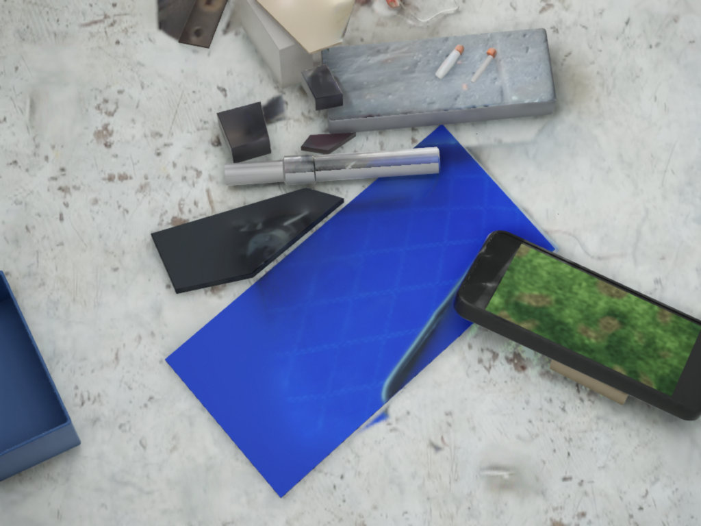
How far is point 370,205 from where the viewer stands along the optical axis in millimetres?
1443

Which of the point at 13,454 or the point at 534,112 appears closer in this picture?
the point at 13,454

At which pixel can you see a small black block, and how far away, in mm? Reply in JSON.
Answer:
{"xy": [245, 125], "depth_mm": 1440}

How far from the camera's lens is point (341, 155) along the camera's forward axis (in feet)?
4.72

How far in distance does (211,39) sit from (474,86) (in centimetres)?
18.1

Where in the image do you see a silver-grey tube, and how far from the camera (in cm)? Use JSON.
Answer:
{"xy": [302, 174], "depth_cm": 143.5}

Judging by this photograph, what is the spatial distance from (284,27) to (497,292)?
217 mm

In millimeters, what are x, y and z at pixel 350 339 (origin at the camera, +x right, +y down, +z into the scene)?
(0, 49, 1412)

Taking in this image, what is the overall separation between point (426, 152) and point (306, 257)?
0.10 meters

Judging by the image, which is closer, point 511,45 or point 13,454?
point 13,454

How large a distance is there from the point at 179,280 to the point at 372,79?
0.18 m

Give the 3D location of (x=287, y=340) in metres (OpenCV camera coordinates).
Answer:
(-0.040, 0.049, 1.412)

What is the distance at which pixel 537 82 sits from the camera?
144.5 centimetres

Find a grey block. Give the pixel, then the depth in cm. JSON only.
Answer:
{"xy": [398, 98], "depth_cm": 144.3}

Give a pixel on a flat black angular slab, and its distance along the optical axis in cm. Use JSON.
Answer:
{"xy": [205, 255], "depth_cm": 142.5}

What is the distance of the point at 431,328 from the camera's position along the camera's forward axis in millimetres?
1415

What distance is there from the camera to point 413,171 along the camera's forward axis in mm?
1437

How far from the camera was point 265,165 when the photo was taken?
143.8 cm

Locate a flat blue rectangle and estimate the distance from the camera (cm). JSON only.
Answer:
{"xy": [383, 325], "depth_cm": 141.5}

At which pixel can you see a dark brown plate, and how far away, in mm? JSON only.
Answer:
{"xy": [200, 30], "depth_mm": 1485}

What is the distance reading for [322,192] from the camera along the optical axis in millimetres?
1439

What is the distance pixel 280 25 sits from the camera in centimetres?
142.1
